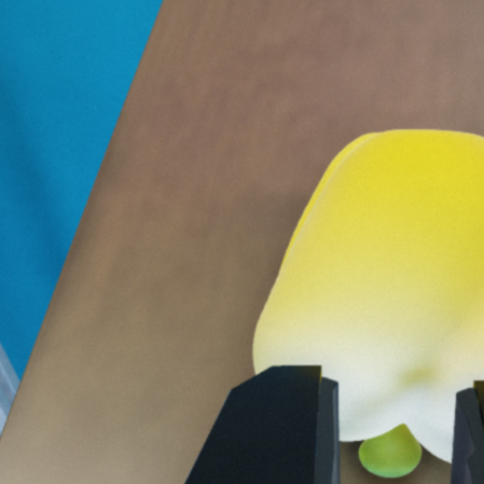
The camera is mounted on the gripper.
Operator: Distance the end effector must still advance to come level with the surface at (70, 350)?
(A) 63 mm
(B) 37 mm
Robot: (B)
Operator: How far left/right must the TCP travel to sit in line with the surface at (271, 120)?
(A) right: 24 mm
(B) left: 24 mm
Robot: (B)
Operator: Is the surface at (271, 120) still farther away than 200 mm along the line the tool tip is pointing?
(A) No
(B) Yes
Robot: (A)
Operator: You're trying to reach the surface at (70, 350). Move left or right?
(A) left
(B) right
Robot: (A)
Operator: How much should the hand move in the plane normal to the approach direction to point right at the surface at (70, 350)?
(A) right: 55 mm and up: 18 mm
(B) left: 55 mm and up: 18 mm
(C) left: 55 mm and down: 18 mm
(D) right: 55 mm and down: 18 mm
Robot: (C)
